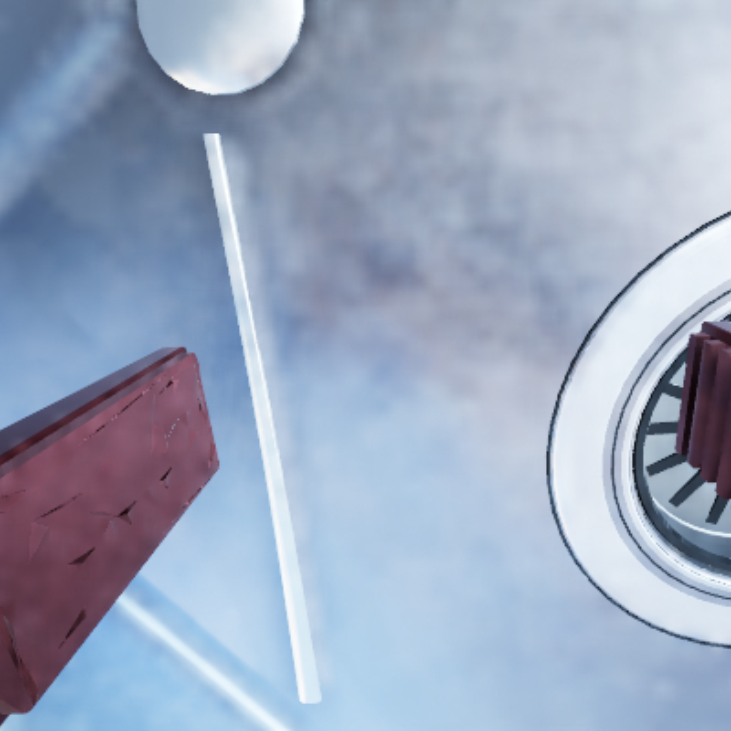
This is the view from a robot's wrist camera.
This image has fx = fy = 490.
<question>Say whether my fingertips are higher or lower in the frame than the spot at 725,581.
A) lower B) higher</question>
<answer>B)</answer>
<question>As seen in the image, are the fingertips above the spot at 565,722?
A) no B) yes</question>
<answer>B)</answer>
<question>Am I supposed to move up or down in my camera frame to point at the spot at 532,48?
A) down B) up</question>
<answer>B)</answer>
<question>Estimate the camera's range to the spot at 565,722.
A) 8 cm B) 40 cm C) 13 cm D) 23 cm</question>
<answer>C)</answer>
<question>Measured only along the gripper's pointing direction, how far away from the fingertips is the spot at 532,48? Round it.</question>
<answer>3 cm</answer>
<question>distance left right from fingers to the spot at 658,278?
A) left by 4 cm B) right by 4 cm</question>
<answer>B)</answer>
